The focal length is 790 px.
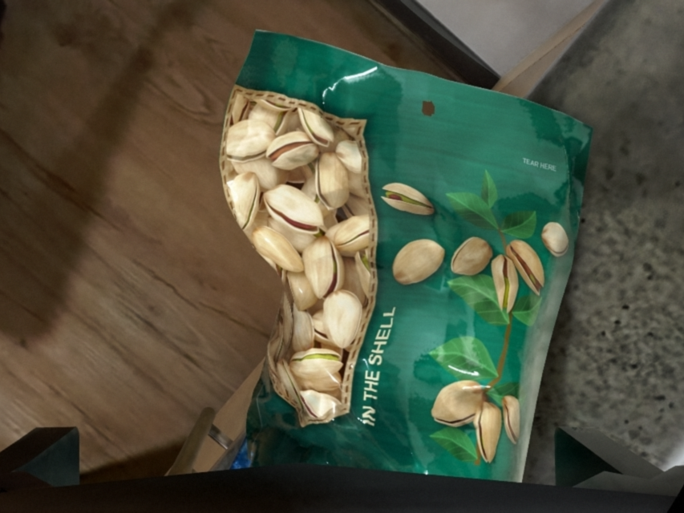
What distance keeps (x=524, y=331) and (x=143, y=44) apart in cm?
101.1

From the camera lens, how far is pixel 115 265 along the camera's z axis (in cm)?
114.2

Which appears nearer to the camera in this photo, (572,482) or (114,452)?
(572,482)

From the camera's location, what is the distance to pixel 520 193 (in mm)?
285

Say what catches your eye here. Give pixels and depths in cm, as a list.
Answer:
- green sachet (375,324): 23.8 cm

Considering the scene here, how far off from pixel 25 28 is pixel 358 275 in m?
1.060

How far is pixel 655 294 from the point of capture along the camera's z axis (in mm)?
307

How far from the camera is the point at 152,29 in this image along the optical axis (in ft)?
3.766

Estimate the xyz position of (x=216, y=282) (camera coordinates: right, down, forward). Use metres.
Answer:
(-0.184, 0.038, 1.153)

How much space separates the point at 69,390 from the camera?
113.7cm

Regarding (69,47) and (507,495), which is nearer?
(507,495)

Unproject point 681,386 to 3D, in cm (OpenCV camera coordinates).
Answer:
(13.1, 5.0, 30.8)

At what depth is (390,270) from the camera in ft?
0.821

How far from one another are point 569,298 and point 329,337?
0.371 feet

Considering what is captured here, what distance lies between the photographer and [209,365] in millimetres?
1152

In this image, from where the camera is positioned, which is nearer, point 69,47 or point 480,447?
point 480,447

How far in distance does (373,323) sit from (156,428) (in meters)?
0.978

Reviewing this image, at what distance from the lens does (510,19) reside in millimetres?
913
